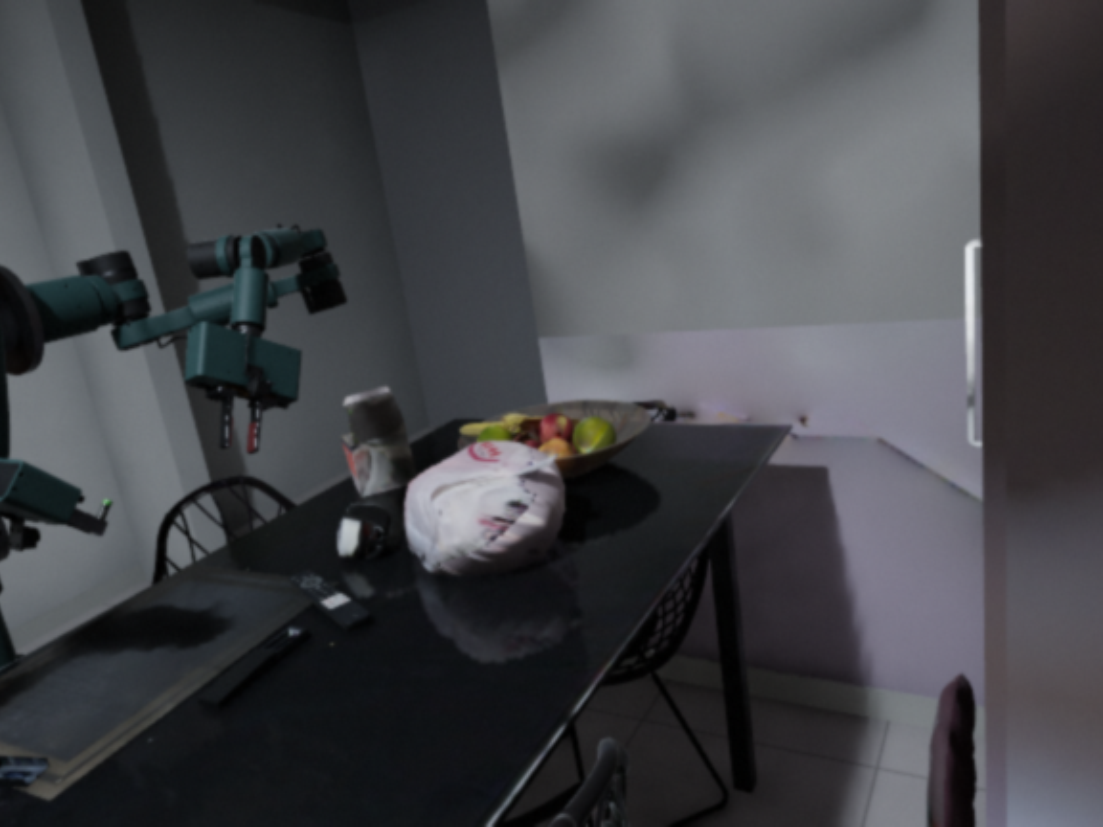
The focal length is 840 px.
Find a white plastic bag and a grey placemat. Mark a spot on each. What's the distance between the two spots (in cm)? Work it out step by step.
White plastic bag: pixel (489, 483), depth: about 115.6 cm
Grey placemat: pixel (104, 665), depth: about 109.4 cm
Gap in the image plane: about 55.3 cm
Depth gap = 115.6 - 109.4 = 6.2 cm
Distance = sqrt(gap in the image plane^2 + depth gap^2) = sqrt(55.3^2 + 6.2^2) = 55.6 cm
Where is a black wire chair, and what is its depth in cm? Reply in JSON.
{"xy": [703, 559], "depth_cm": 163.2}
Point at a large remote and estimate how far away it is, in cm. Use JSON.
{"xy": [360, 617], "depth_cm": 108.2}
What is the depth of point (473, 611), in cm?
108.1
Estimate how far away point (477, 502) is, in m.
1.12
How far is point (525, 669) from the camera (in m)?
0.94
